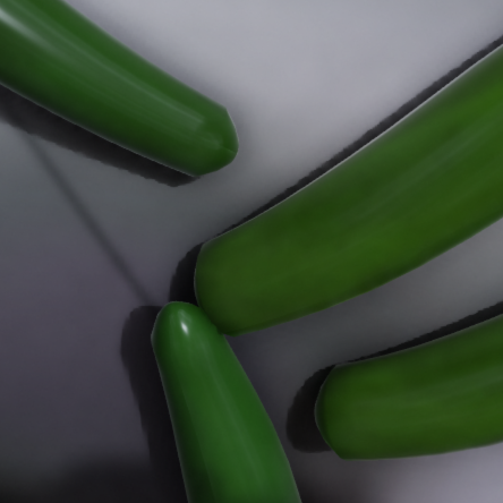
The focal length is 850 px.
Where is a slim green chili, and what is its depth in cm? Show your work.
Pixel: (203, 378)
Opposite edges: (173, 431), (266, 410)
Apparent size = √((266 − 173)² + (431 − 410)²) = 95 px
Actual size ≈ 1.7 cm
Depth = focal length × actual size / apparent size = 850 × 1.7 / 95 = 15.2 cm
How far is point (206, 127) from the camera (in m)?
0.131
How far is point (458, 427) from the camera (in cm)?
14.2
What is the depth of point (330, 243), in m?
0.128
